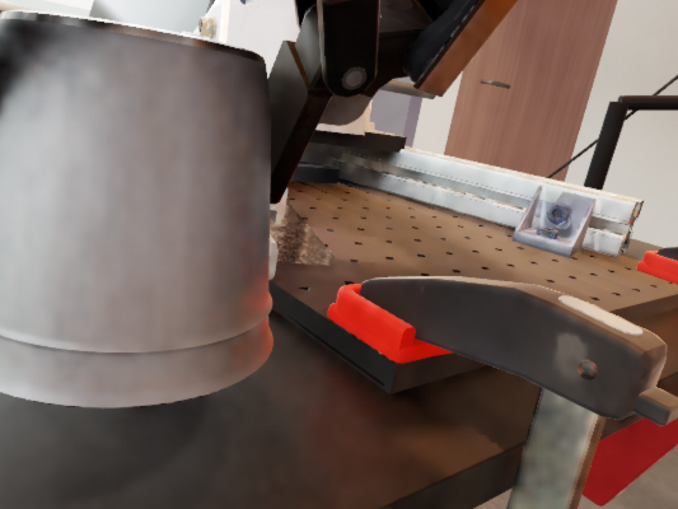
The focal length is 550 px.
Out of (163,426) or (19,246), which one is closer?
(19,246)

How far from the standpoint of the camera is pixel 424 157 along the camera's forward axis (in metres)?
0.465

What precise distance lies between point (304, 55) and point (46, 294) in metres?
0.075

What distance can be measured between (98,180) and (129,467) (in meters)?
0.068

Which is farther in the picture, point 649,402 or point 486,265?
point 486,265

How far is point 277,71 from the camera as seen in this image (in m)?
0.135

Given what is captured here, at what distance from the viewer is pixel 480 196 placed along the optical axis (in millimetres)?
454

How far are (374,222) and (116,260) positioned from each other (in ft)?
0.926

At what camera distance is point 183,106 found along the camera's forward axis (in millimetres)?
102

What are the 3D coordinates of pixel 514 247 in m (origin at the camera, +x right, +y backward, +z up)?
(0.118, -0.377, 0.005)

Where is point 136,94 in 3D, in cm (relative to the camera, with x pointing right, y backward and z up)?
(-3.7, -9.8, 2.9)

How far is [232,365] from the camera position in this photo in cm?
12.2

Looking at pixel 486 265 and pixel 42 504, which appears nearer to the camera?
pixel 42 504

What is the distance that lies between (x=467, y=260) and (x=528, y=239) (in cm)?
9.1

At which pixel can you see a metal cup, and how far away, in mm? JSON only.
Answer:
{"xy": [166, 194], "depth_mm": 104}

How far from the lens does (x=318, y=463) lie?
0.139 meters

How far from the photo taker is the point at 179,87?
0.334 ft

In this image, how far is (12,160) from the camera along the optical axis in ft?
0.329
